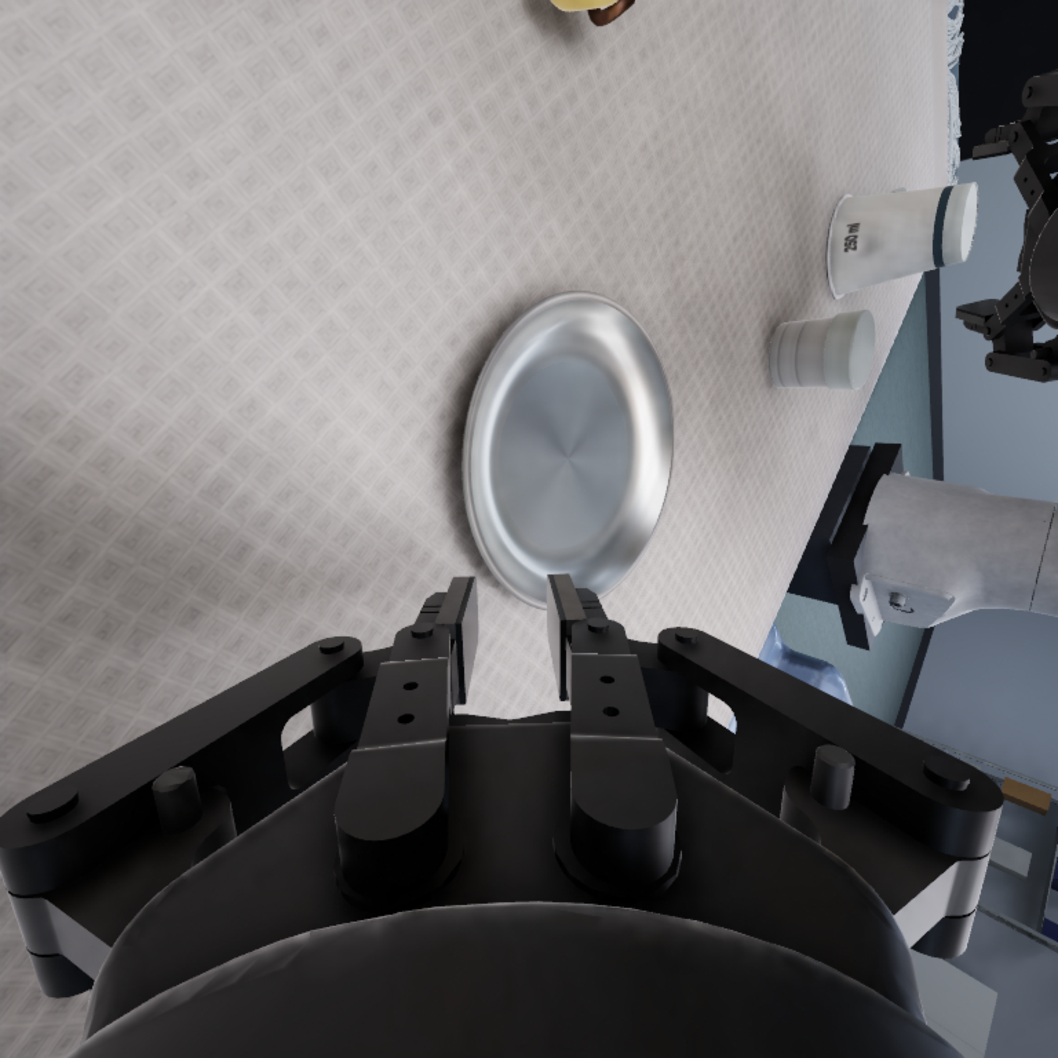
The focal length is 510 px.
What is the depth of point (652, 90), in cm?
24.1
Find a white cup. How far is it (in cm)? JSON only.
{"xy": [940, 225], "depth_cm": 36.1}
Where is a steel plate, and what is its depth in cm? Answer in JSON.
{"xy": [579, 474], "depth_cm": 24.8}
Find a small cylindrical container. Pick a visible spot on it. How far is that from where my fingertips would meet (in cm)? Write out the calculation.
Where the fingertips would meet: pixel (512, 613), depth: about 15.4 cm
Small cylindrical container: pixel (794, 339), depth: about 35.4 cm
Forward = object depth - fingertip depth = 35.4 - 15.4 = 20.0 cm
Right of the fingertips: about 19.0 cm
Down from the fingertips: about -15.7 cm
Total distance = sqrt(forward^2 + right^2 + down^2) = sqrt(20.0^2 + 19.0^2 + (-15.7)^2) = 31.7 cm
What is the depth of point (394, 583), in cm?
19.0
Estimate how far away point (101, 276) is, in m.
0.122
